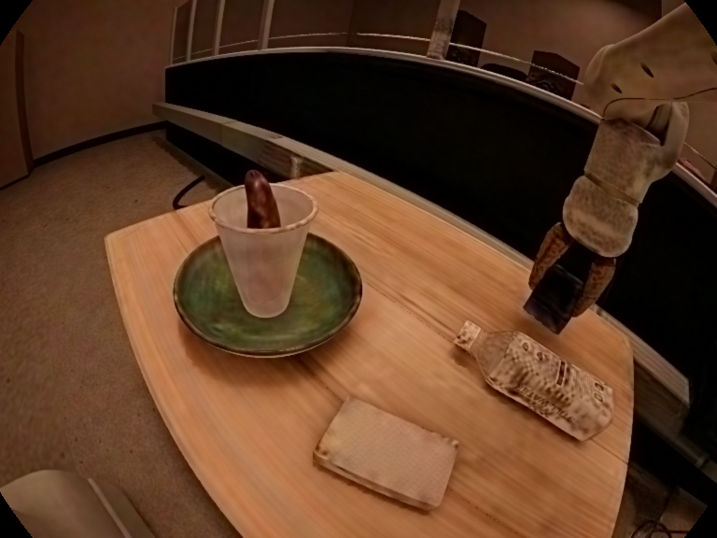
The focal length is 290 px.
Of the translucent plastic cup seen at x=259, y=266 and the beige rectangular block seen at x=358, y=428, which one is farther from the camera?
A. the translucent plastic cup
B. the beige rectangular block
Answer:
A.
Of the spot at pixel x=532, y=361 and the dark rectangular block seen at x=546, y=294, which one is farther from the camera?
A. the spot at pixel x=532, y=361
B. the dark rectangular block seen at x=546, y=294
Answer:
B.
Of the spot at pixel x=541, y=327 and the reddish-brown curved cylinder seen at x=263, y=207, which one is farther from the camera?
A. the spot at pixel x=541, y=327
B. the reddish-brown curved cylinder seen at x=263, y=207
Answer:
A.
